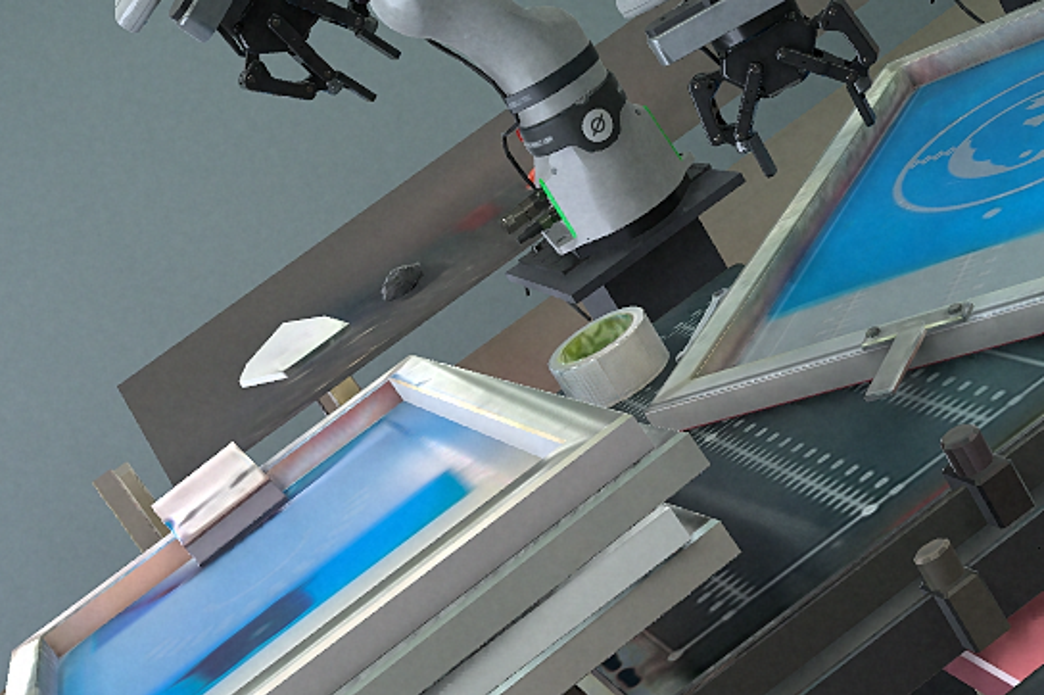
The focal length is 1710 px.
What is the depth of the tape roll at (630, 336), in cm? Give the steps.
Actual size ≈ 10.0 cm
Edge pixels: (562, 390), (656, 330)
Size in pixels = √((656 − 562)² + (390 − 330)²) = 112 px
Distance from the camera = focal length × actual size ÷ size in pixels = 1710 × 10.0 ÷ 112 = 152.7 cm
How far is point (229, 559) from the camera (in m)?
1.46
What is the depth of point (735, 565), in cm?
115.8
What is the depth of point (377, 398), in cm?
158.9
